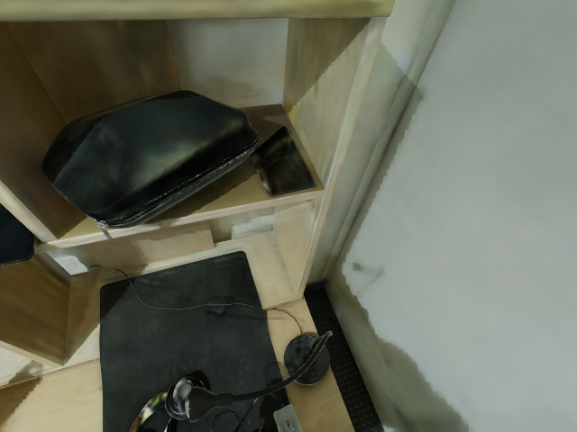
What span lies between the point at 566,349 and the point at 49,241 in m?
0.84

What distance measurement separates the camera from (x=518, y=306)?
23.38 inches

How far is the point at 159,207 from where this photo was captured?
37.0cm

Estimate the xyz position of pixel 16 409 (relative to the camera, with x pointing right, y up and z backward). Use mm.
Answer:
(-598, -428, -683)

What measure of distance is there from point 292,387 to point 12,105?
75.6cm

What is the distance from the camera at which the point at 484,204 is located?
622 mm

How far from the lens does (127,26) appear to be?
1.414 ft

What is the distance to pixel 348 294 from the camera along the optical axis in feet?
4.64

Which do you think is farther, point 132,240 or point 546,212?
point 132,240

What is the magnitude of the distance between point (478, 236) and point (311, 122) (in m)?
0.46

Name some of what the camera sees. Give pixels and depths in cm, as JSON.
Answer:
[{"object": "black zipped bag", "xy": [131, 165], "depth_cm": 34.8}, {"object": "black gooseneck lamp", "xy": [303, 370], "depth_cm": 38.8}]

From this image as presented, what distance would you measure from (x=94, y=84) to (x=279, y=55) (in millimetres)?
324

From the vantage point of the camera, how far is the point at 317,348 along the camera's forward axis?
42.5 cm

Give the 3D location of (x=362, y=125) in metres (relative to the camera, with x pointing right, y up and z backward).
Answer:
(0.203, 0.246, -0.806)

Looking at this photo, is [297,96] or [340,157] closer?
[340,157]

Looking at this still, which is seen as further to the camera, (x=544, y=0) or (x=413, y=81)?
(x=413, y=81)

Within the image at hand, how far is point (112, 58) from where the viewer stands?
45.6 centimetres

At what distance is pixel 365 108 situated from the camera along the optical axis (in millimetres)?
761
